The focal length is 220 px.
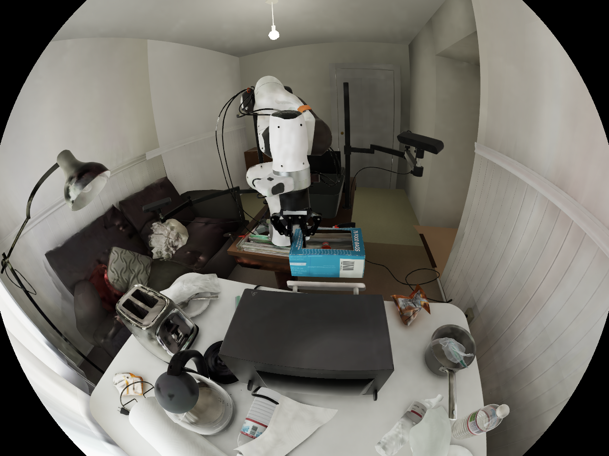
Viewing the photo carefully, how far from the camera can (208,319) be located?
67.9cm

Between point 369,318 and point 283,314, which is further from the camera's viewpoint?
point 283,314

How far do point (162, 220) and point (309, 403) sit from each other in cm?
114.1

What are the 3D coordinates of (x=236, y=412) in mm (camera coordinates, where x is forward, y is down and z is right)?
(403, 482, -177)

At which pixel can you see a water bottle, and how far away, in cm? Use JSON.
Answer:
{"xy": [454, 423], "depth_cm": 28.8}

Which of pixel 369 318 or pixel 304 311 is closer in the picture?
pixel 369 318

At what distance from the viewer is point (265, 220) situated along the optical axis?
115.3cm

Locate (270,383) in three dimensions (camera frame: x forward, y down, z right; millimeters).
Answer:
(397, 349, -76)

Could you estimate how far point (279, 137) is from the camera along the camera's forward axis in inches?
16.54

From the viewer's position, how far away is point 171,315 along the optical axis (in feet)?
1.666

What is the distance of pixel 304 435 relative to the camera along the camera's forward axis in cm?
34.9

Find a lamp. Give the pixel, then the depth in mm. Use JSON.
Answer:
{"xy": [86, 180], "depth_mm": 371}

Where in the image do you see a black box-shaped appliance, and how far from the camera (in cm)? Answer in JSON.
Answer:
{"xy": [322, 358], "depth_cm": 36.3}

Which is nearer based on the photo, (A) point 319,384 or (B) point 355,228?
(A) point 319,384

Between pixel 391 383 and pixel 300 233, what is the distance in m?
0.507

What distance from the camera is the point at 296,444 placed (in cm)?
32.5

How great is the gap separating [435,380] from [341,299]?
388 millimetres

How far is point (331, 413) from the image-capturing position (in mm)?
402

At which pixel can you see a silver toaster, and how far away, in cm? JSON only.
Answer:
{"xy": [165, 340], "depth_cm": 47.3}

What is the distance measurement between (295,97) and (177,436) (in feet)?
3.139

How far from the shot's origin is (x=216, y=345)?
1.870ft
